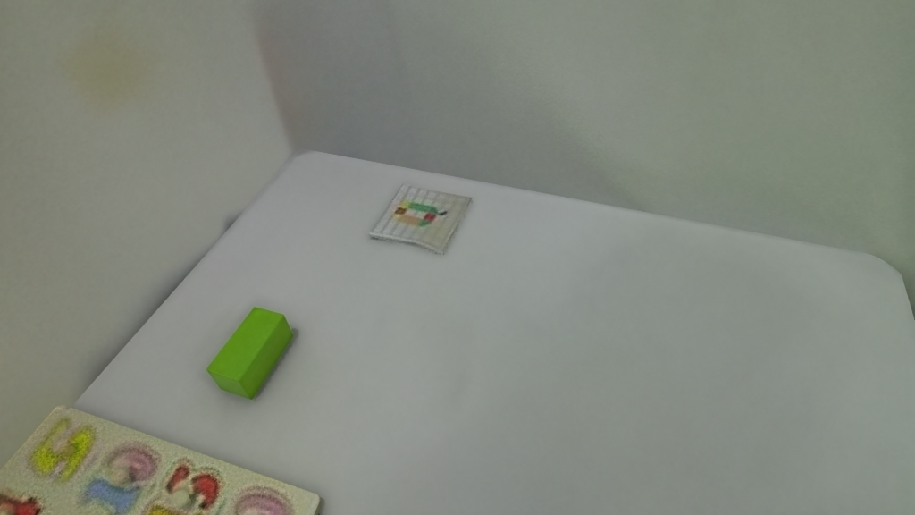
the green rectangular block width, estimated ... 4.0 centimetres.
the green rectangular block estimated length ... 6.9 centimetres.
